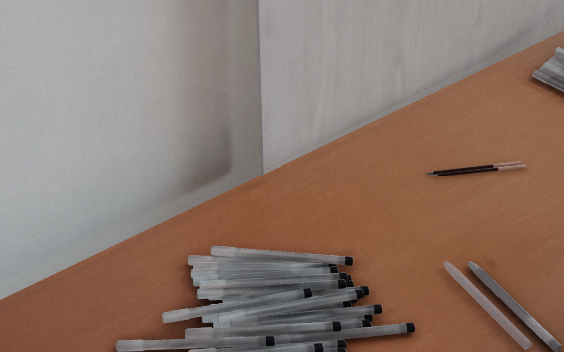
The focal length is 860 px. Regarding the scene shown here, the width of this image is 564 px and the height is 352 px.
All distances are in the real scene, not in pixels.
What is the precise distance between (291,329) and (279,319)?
0.02 meters

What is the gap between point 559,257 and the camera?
0.90m

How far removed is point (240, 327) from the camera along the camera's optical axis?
0.79 m

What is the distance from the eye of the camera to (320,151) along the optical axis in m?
1.04

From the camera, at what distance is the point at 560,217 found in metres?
0.95

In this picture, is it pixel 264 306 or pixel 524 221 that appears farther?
pixel 524 221

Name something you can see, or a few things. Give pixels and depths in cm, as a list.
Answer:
- grey pen (238, 331): 78.9 cm

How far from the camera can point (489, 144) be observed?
3.478 feet

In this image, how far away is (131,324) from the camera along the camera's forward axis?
817 mm

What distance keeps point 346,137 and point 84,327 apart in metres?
0.42

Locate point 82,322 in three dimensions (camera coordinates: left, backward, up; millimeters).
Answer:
(192, -819, -141)

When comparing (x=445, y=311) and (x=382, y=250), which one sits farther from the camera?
(x=382, y=250)

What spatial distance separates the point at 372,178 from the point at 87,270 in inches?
13.52

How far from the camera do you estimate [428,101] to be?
1.14 metres

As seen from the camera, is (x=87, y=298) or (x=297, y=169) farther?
(x=297, y=169)

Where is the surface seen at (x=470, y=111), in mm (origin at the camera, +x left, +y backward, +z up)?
(-244, -1118, 84)

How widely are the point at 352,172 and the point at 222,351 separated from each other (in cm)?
31.6

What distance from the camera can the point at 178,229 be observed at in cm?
92.7
